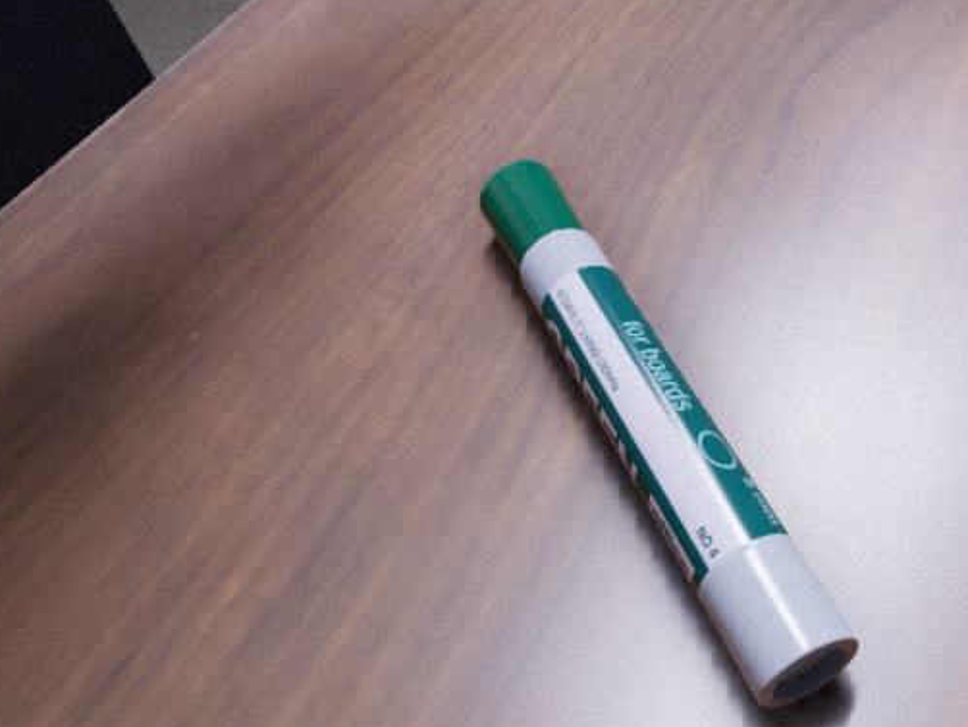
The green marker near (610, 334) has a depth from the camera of eighteen centimetres.
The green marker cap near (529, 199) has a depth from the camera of twenty-one centimetres.
